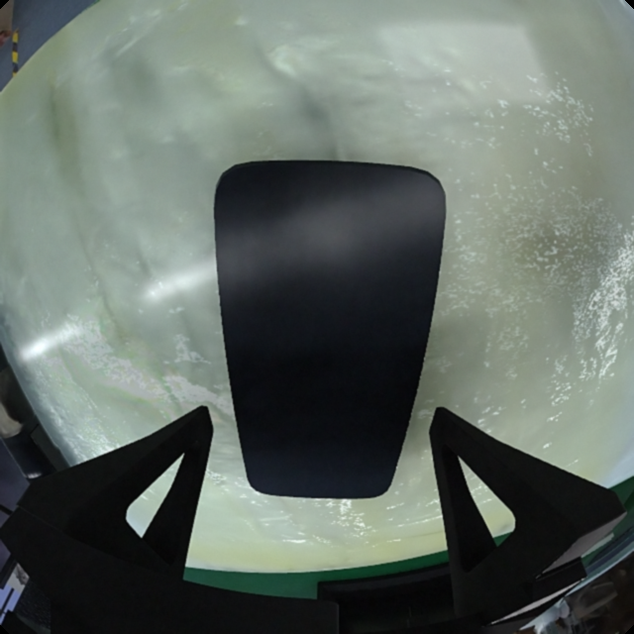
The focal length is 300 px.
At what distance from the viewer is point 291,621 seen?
2.8 cm

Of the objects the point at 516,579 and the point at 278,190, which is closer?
the point at 516,579

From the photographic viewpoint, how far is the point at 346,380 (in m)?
0.112

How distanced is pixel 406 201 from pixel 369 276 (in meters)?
0.027

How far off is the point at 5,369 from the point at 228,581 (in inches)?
16.09

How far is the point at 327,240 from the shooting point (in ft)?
0.303

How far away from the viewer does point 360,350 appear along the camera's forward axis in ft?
0.351

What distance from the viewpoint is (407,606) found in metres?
0.282

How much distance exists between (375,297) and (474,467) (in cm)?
6.2

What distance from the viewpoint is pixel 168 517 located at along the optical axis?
81 millimetres

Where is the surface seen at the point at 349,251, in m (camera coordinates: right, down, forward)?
(0.010, -0.021, 0.093)

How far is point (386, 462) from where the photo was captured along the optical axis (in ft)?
0.427

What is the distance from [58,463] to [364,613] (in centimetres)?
43.6

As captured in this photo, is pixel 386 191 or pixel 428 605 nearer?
pixel 386 191

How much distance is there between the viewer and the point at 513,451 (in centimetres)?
6.5

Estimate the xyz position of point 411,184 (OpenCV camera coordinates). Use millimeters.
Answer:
(29, -41, 84)

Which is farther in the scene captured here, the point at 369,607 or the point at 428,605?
the point at 369,607
